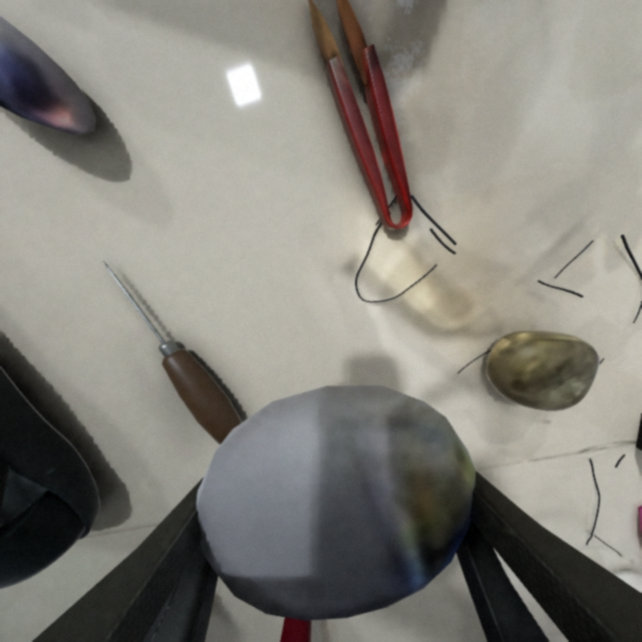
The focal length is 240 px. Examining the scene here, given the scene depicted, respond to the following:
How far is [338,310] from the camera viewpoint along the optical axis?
0.517ft

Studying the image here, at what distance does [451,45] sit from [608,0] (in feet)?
0.25

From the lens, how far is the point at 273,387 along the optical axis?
0.570 ft

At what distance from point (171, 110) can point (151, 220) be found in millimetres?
56

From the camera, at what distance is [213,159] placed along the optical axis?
0.13 meters

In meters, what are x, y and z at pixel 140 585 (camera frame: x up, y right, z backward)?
(-0.053, -0.036, -0.048)

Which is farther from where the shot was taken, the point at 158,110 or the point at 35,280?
the point at 35,280

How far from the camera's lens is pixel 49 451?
0.502 feet

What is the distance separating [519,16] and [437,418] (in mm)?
193

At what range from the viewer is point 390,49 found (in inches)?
4.59

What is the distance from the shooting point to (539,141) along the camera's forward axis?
5.19 inches

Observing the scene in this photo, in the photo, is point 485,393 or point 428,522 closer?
point 428,522

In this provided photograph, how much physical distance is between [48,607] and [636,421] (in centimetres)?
59.1

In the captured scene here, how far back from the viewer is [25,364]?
16.0cm

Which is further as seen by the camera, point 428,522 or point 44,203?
point 44,203

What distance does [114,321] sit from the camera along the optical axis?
153mm

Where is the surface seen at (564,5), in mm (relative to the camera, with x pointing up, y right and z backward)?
(153, 118, -114)

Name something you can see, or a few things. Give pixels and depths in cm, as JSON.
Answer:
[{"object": "red thread snips", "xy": [324, 38], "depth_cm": 10.9}, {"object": "awl", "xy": [209, 398], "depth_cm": 15.2}]
